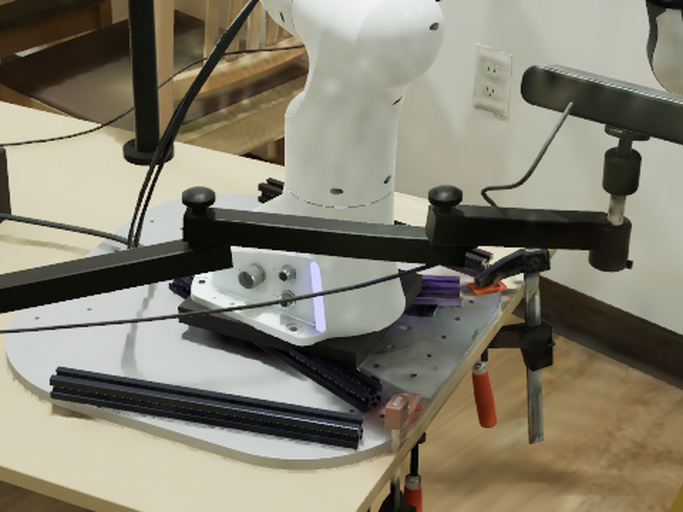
the point at (147, 293) depth estimate: 1.85m
the point at (628, 242) vs the point at (357, 278) farther: The point at (357, 278)
depth of the point at (222, 322): 1.74m
the point at (668, 457) observed depth: 2.85m
the point at (636, 13) ↔ the point at (609, 7) distance: 0.05m
